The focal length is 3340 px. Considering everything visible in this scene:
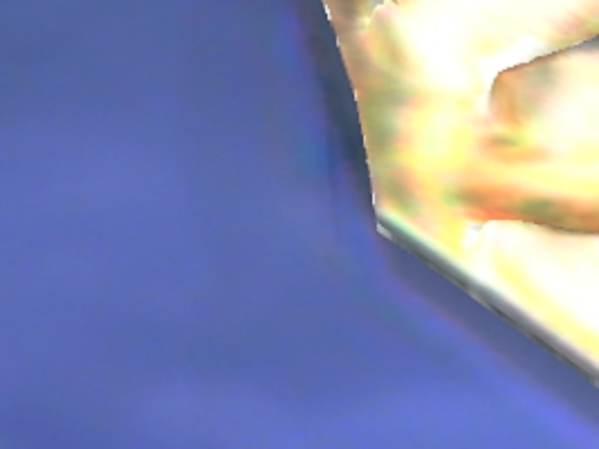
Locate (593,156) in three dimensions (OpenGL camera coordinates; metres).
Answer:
(0.044, 0.010, -0.504)

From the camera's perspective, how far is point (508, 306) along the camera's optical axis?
1.571 ft

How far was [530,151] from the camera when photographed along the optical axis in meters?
0.51

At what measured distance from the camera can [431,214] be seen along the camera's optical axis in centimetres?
49.4

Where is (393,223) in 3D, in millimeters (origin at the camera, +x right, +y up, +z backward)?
(14, 0, -493)

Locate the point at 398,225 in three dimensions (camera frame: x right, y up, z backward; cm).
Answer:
(1.5, 0.0, -49.2)

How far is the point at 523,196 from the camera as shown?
497 millimetres

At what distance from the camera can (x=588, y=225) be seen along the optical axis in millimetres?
492

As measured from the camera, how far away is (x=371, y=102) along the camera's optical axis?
0.52 metres

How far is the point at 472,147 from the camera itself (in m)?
0.51

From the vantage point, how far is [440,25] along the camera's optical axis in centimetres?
52.1

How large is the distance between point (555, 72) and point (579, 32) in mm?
20

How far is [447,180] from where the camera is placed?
500mm
